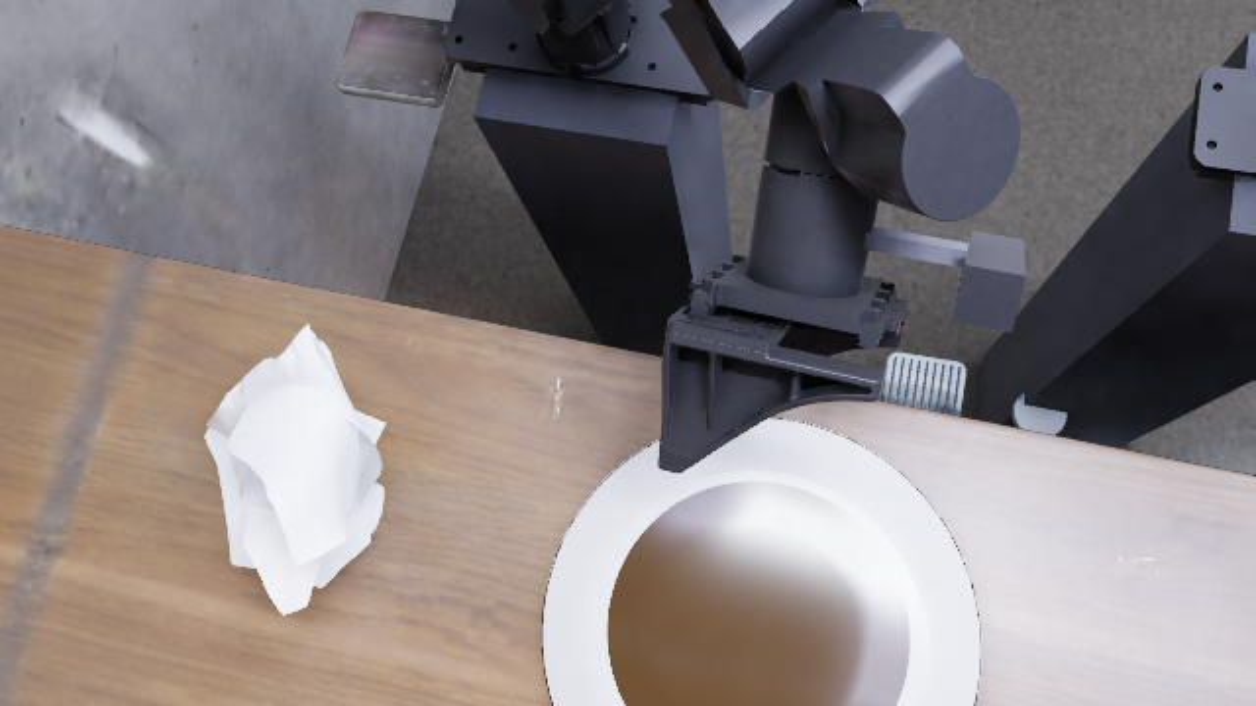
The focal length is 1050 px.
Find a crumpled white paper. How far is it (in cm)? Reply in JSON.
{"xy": [297, 465], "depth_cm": 56.9}
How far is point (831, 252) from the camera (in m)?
0.484
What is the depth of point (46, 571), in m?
0.695
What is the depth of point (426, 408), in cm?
69.1
